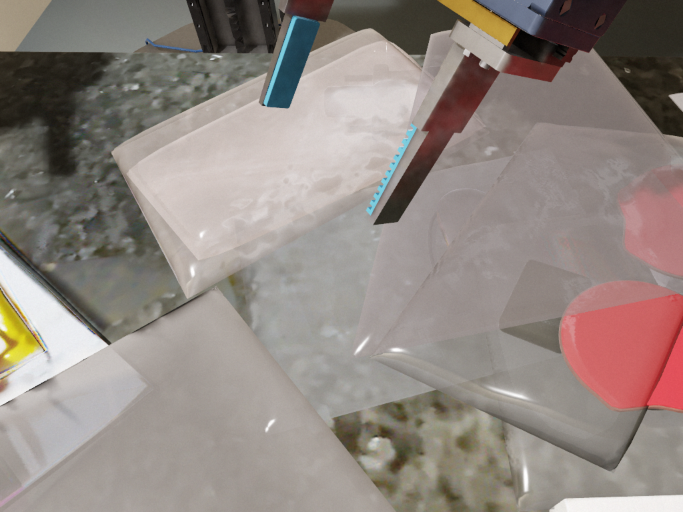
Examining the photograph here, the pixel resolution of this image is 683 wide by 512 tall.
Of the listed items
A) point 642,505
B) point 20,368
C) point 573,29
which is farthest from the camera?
point 20,368

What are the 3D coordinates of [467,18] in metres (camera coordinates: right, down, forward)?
(0.043, -0.081, 0.182)

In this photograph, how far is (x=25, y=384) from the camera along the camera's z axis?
270 mm

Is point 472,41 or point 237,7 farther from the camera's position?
point 237,7

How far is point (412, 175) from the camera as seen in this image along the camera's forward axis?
228 millimetres

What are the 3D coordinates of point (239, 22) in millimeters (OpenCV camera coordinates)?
(-182, -416, 956)

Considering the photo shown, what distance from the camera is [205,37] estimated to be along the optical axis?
0.946 meters

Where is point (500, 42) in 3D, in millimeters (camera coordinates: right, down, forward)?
(52, -69, 174)

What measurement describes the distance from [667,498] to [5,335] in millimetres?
312

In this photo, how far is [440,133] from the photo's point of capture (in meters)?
0.217

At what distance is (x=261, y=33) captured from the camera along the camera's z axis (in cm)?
97.2

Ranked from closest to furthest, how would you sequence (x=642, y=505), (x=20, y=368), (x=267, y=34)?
(x=642, y=505) < (x=20, y=368) < (x=267, y=34)

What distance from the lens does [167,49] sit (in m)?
1.097

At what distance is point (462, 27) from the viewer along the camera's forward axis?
182 millimetres

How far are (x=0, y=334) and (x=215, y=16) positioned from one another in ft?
2.681

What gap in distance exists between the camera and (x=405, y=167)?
0.222m

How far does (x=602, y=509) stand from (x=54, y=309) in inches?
10.99

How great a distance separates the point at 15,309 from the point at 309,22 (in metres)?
0.216

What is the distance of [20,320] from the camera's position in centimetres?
28.5

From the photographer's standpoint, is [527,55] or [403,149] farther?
[403,149]

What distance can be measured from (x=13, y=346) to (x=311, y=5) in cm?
23.0

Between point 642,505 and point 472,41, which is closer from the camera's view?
point 472,41

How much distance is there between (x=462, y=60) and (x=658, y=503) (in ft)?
0.595
